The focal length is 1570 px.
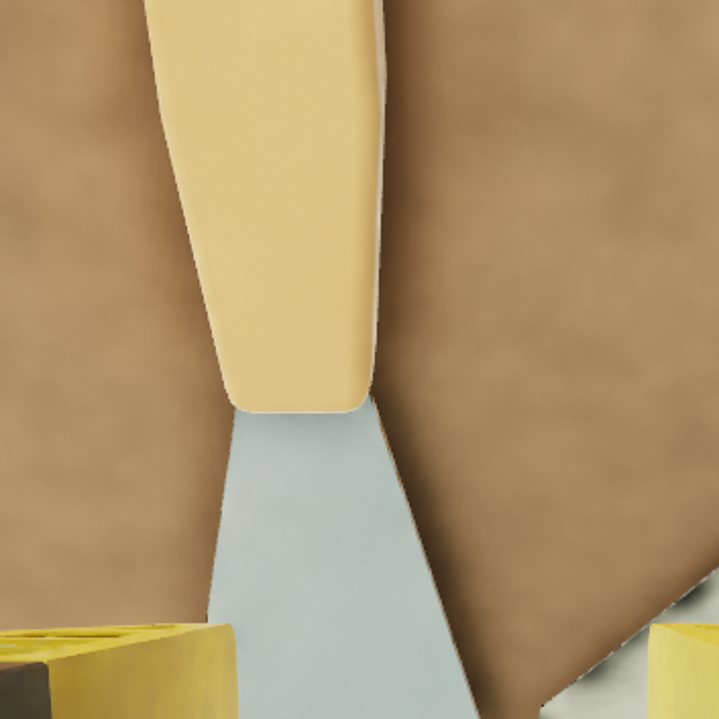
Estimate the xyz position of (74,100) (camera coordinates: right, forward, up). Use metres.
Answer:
(-0.040, 0.224, 0.036)

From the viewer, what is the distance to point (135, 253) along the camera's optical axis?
239 millimetres

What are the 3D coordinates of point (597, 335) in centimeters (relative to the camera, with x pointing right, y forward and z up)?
(3.7, 24.2, 0.4)

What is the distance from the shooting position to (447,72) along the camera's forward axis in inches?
8.54

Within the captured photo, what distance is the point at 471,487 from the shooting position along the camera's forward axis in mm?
263

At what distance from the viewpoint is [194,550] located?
0.275 meters

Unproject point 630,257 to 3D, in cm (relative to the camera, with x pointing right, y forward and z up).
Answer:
(4.1, 23.3, 1.5)

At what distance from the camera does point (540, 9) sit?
0.689 feet

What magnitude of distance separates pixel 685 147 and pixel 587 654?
10.6cm

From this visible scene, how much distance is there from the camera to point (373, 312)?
227 millimetres

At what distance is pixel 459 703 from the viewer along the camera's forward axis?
0.922 feet

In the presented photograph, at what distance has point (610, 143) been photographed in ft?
0.727

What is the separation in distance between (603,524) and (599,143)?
0.242ft

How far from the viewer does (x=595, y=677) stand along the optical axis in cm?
28.4
